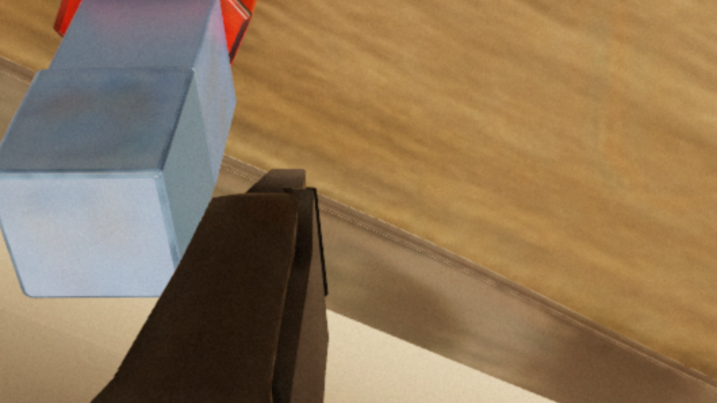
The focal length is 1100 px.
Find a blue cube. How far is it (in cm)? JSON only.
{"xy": [142, 177], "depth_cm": 17.8}
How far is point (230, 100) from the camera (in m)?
0.235
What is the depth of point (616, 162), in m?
0.308
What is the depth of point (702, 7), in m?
0.277
